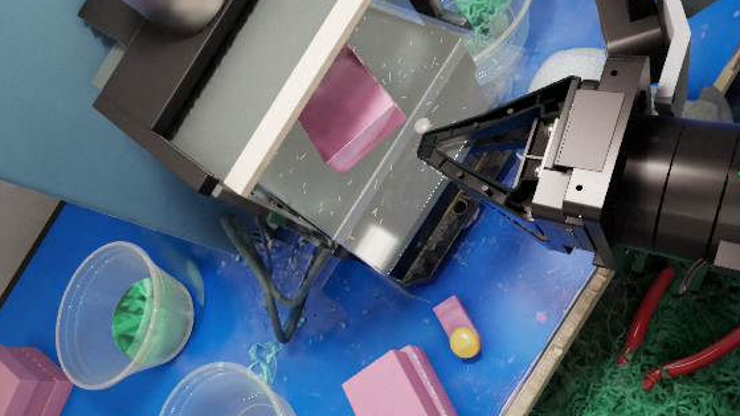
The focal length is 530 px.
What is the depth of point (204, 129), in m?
0.256
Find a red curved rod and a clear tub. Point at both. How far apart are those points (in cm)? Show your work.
Red curved rod: pixel (715, 354), depth ≈ 40.9 cm
Clear tub: pixel (171, 319), depth ≈ 48.6 cm
Offset across the image ≈ 44.8 cm
Depth offset = 48.6 - 40.9 = 7.7 cm
Total distance = √(offset across the image² + depth offset²) = √(44.8² + 7.7²) = 45.5 cm
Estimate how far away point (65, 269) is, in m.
0.651
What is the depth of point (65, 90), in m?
0.332
